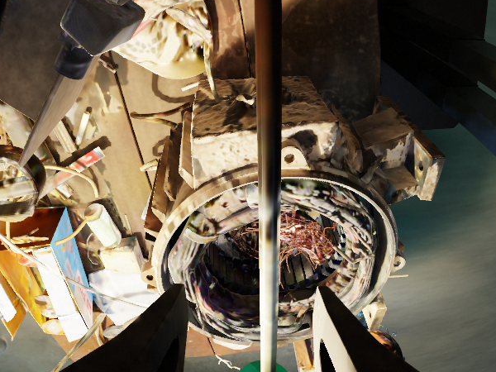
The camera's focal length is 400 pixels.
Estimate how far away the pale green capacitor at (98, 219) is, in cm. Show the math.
True size ~ 6.7 cm
Opposite edges: (89, 205), (115, 246)
Size in pixels = sqrt((115 - 89)**2 + (246 - 205)**2) = 49 px
Distance = focal length * true size / size in pixels = 400 * 6.7 / 49 = 54.7 cm
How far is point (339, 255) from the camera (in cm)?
43.9
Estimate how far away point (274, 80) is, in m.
0.089
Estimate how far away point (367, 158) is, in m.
0.368
